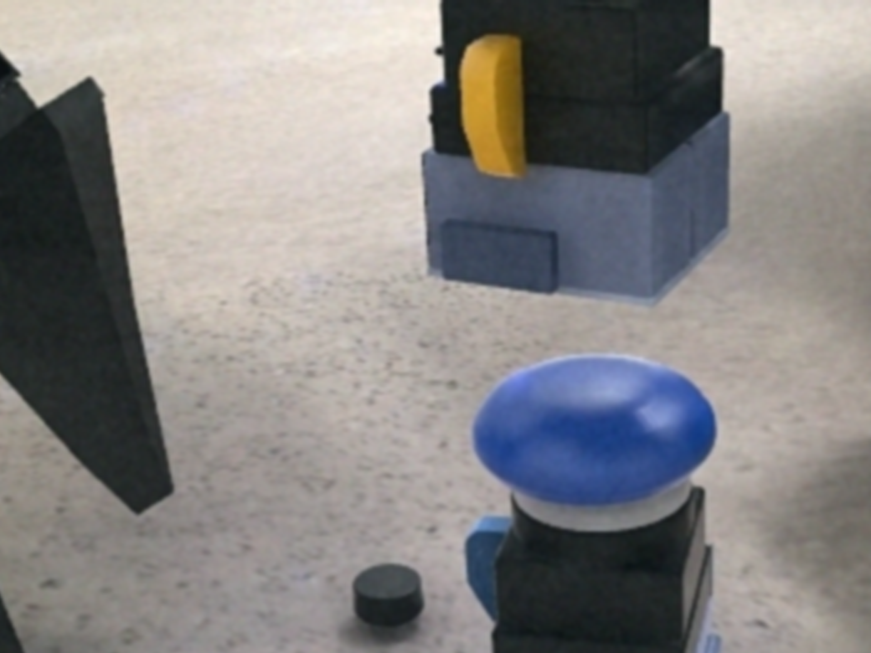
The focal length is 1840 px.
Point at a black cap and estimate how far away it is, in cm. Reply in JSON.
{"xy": [395, 592], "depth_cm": 36.9}
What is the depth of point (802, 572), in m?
0.381
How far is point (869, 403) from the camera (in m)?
0.446
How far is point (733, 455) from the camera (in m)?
0.428
